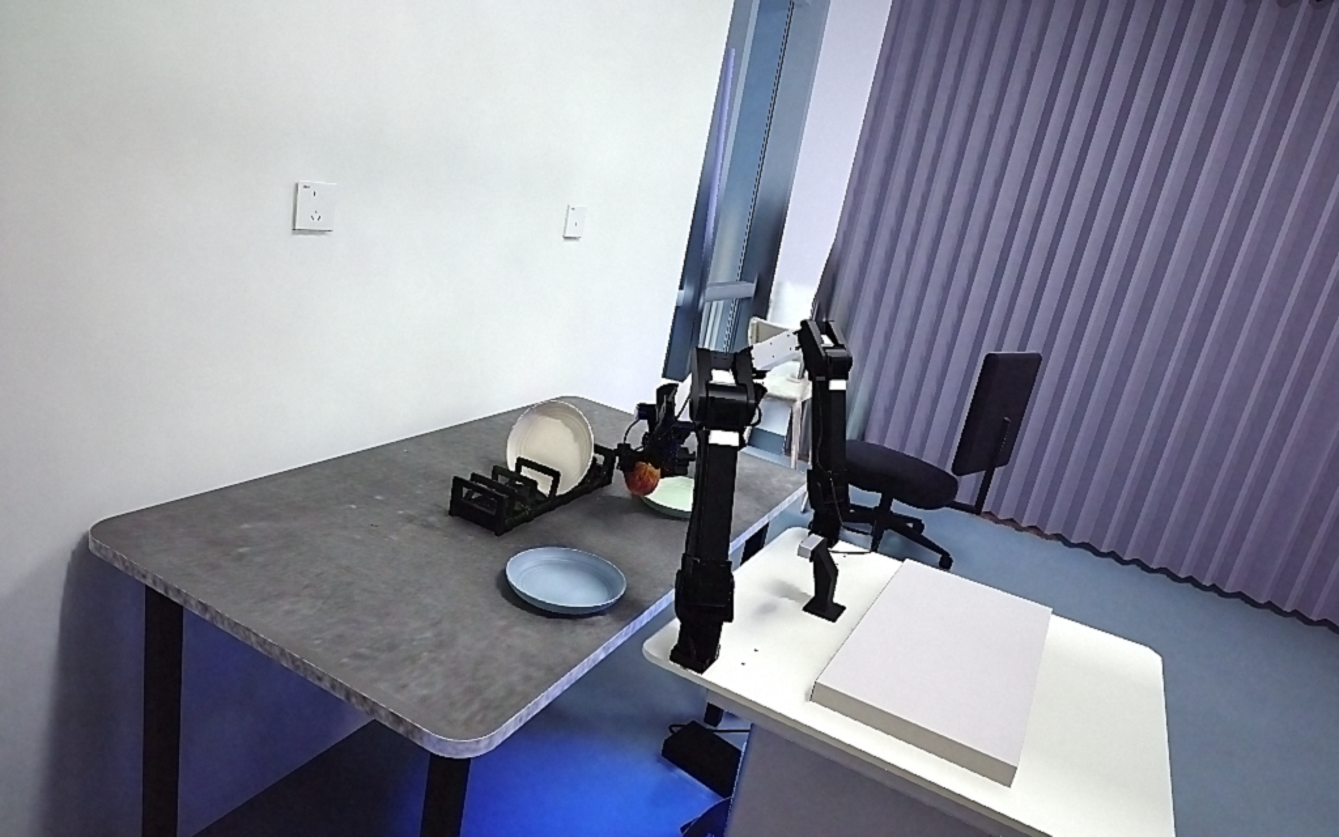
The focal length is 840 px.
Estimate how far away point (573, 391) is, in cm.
249.6
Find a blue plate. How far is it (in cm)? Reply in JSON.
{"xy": [568, 591], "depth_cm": 135.4}
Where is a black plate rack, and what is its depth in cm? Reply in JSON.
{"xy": [521, 504], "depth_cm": 158.6}
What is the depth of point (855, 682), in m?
1.189
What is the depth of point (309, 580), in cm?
125.1
